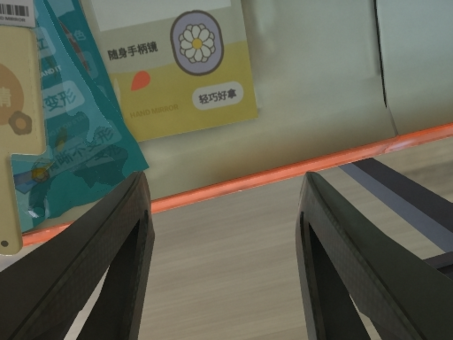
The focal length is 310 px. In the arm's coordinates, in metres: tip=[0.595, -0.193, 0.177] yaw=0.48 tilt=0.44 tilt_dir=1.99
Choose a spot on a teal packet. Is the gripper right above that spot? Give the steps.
Teal packet: at (83, 41)
Spot straight below the gripper: (218, 113)
Gap right in the picture ≈ -0.102 m
Gap up in the picture ≈ 0.055 m
Picture right, in the arm's axes = (cos(yaw), sin(yaw)) = (cos(0.48), sin(0.48)) = (0.887, 0.462)
Picture up, in the arm's axes = (-sin(yaw), cos(yaw)) = (-0.462, 0.887)
Move = gap right * picture right + gap up * picture up = -0.102 * (0.887, 0.462) + 0.055 * (-0.462, 0.887) = (-0.116, 0.002) m
New position = tip + move = (0.595, -0.193) + (-0.116, 0.002) = (0.479, -0.191) m
Length of the move = sqrt((-0.116)^2 + 0.002^2) = 0.116 m
Lined up (within 0.02 m)? 0.116 >= 0.02, so no
